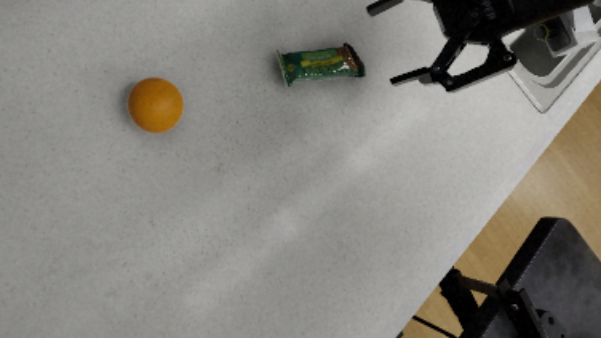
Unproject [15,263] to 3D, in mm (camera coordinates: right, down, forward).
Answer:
(-274, 90, 249)

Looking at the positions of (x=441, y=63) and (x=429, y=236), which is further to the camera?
(x=429, y=236)

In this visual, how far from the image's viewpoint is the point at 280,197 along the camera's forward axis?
1.255ft

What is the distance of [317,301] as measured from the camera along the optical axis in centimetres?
39.3

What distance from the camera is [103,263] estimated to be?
0.285 meters

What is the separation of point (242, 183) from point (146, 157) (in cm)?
11.5

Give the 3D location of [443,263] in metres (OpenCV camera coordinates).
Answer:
(0.173, 0.116, 0.485)

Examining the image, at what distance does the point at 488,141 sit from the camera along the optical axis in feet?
1.824

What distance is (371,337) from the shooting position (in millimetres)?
422

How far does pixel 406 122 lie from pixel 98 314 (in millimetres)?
454

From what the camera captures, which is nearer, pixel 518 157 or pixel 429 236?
pixel 429 236

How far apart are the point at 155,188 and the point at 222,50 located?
0.192 m

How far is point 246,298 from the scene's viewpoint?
353mm

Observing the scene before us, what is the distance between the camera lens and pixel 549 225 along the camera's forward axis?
596 mm

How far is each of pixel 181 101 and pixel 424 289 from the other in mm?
388

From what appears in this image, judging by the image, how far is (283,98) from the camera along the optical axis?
397 millimetres

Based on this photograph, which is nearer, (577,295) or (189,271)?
(189,271)
